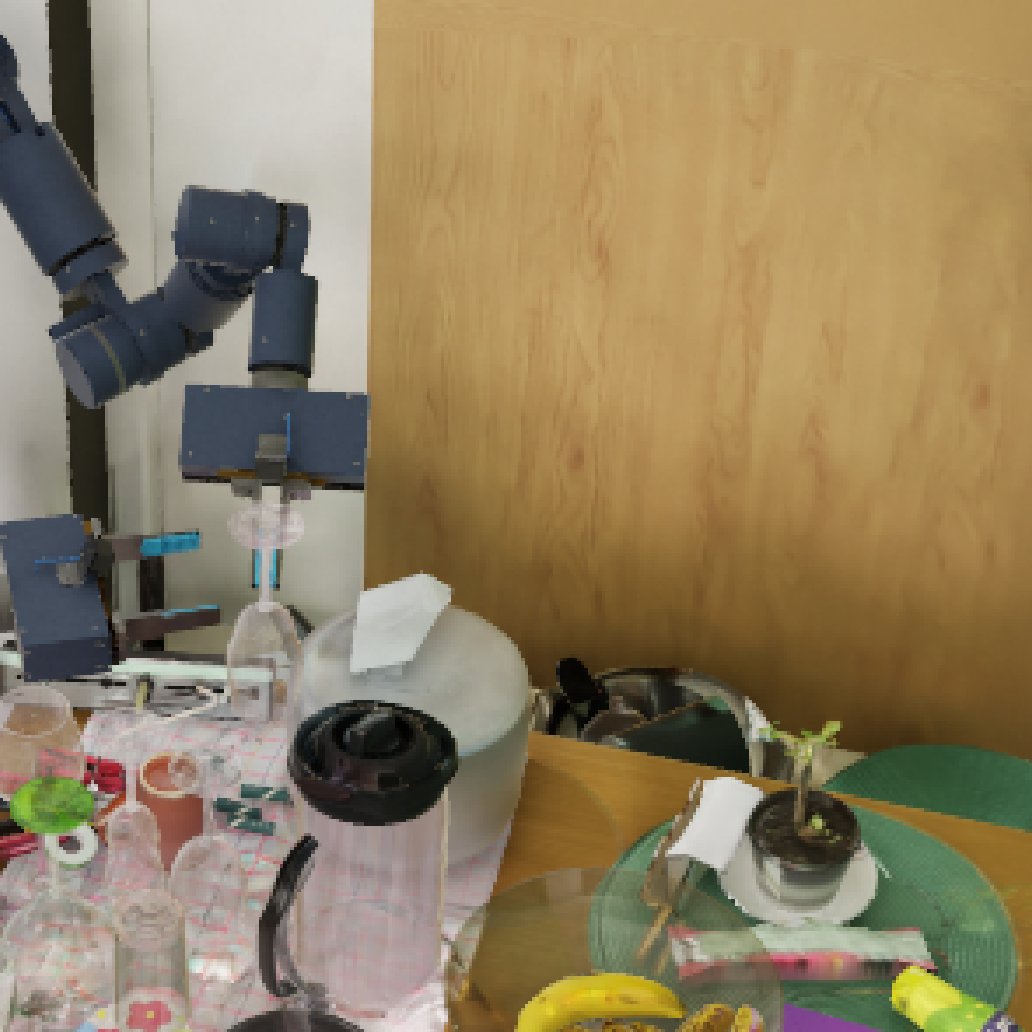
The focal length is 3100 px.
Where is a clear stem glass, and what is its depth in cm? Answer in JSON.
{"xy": [271, 676], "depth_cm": 269.5}
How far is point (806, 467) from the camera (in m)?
3.318
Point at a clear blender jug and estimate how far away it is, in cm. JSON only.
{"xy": [386, 886], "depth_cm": 267.8}
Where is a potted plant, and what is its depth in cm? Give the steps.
Pixel: (806, 844)
Opposite edges: (749, 824), (852, 813)
Apparent size = √((852 − 749)² + (824 − 813)²) = 104 px
Real size ≈ 9.7 cm
Depth = focal length × real size / apparent size = 3100 × 9.7 / 104 = 289.1 cm
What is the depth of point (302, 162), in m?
3.255
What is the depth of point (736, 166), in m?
3.103
